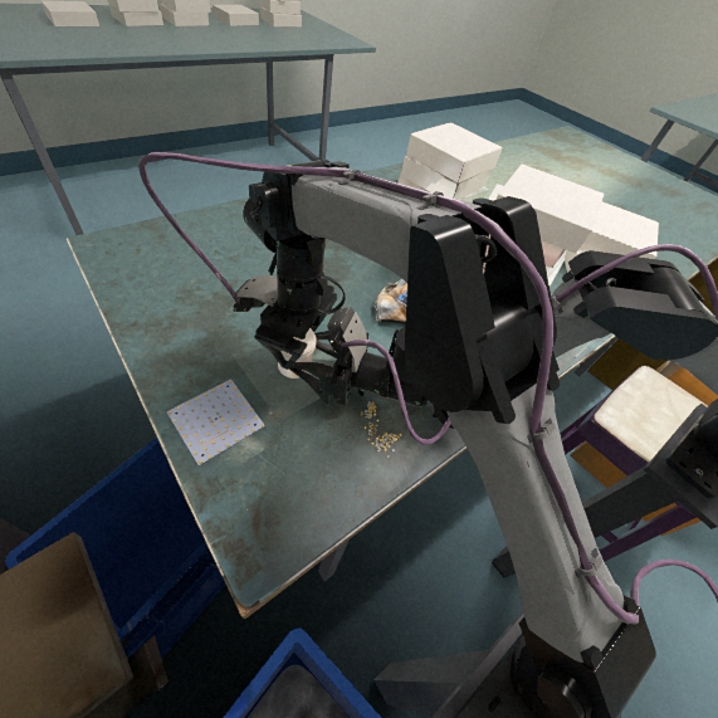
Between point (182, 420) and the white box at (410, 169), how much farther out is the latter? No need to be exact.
Approx. 42cm
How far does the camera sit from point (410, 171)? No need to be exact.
Approx. 97cm
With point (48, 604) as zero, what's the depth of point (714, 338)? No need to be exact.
Approx. -25cm
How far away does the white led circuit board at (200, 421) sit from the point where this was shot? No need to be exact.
Approx. 55cm
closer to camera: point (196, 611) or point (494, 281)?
Point (494, 281)
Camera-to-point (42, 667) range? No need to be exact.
Approx. 60cm
